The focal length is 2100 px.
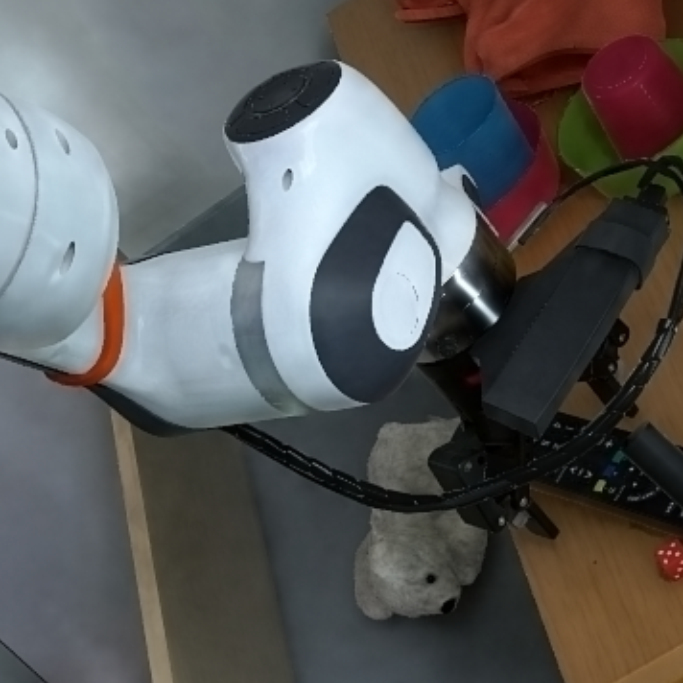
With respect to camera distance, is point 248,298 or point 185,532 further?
point 185,532

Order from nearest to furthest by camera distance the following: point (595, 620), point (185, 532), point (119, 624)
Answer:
point (595, 620)
point (185, 532)
point (119, 624)

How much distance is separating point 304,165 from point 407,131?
0.07 meters

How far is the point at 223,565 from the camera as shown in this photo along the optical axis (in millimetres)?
1697

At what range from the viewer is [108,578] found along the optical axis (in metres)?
2.19

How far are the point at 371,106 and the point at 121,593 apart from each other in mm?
1218

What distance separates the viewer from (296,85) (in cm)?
108.1

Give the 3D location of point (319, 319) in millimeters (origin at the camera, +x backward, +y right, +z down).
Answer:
(-1026, -11, -11)

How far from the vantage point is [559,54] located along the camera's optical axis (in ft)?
4.92

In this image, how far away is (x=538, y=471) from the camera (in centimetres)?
110.6

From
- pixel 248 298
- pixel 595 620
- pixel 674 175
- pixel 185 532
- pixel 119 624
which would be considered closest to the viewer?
pixel 248 298

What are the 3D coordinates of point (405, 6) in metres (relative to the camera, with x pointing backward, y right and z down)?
(-1.689, 0.051, -0.266)

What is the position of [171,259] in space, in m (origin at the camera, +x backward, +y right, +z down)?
(-1.102, -0.089, -0.043)

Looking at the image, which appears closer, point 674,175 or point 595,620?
point 674,175

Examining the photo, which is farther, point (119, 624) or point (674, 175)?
point (119, 624)

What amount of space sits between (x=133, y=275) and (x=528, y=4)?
0.58 meters

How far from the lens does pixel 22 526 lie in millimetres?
2140

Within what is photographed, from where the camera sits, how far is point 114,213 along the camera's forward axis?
892 mm

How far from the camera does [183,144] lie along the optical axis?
6.519 ft

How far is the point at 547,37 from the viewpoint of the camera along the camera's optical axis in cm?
150.8

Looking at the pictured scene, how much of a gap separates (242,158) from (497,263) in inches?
6.52

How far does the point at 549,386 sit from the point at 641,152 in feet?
1.15

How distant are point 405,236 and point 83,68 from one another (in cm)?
91.5
